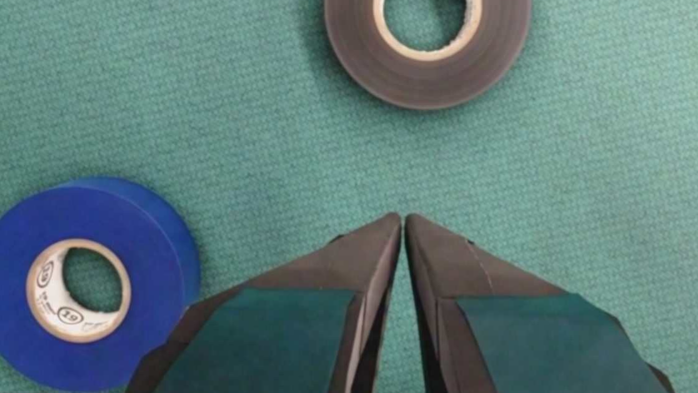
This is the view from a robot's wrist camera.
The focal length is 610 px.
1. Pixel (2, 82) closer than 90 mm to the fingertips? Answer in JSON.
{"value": false}
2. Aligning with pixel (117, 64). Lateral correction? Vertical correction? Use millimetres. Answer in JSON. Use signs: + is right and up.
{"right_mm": -108, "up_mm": 16}
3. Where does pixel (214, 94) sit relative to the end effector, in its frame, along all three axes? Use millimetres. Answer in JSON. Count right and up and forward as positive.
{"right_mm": -71, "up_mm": 6, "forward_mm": 74}
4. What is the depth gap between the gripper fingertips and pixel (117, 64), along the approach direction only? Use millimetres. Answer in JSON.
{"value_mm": 77}
